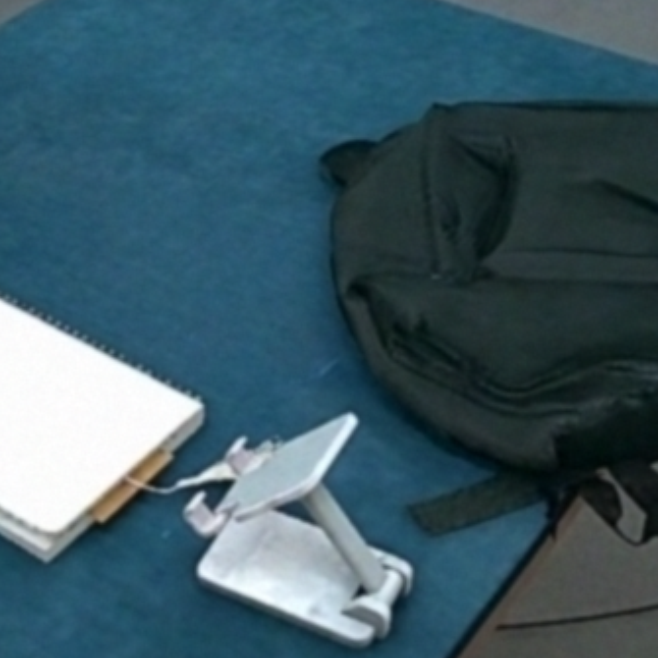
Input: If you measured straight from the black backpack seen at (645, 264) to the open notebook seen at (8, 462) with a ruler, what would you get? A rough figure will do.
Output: The estimated distance from the open notebook seen at (8, 462) to the black backpack seen at (645, 264) is 19 inches.
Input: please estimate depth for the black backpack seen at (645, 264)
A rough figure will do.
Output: Measured from the camera, the black backpack seen at (645, 264) is 42 inches away.
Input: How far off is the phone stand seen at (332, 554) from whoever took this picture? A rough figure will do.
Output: Relative to the camera, the phone stand seen at (332, 554) sits at a depth of 34 inches.
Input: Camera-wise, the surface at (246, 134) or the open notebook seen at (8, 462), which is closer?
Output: Of the surface at (246, 134) and the open notebook seen at (8, 462), the shallower in depth is the open notebook seen at (8, 462).
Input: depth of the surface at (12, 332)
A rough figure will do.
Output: In this image, the depth of the surface at (12, 332) is roughly 39 inches.
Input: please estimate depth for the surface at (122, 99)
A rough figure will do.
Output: From the lens, the surface at (122, 99) is about 49 inches away.
